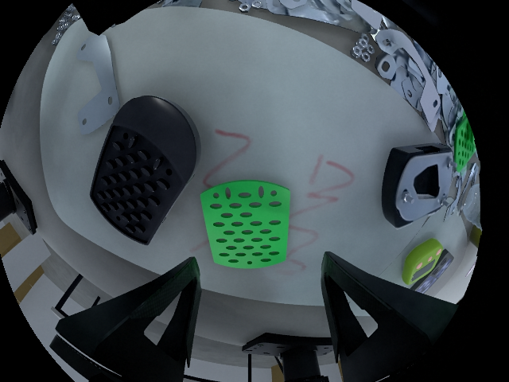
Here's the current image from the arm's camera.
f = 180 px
Input: If the hand keeps moving straight where it points, how far until the fingertips are level with the green digital timer? Tell me briefly.
Output: 2.7 centimetres.
Input: If the hand keeps moving straight where it points, how far until the fingertips are level with the silver metal plate located at (427, 107)? Tell me briefly.
Output: 3.3 centimetres.
Input: If the hand keeps moving straight where it points, how far until the fingertips are level with the point at (378, 228)? Tell me briefly.
Output: 4.4 centimetres.
Input: If the hand keeps moving straight where it points, how far until the fingertips are level with the point at (404, 170)? Tell me briefly.
Output: 2.1 centimetres.
Input: If the hand keeps moving straight where it points, how far until the fingertips are level with the point at (214, 60)? Tell me briefly.
Output: 3.9 centimetres.
Input: The green digital timer, left of the hand or right of it? Tell me briefly.
Output: right
Input: How much should the claw move across and up or down to aim at the silver metal plate located at (427, 107)? Answer in a sentence.
Output: I'd say 13.8 centimetres to the right and 10.6 centimetres up.
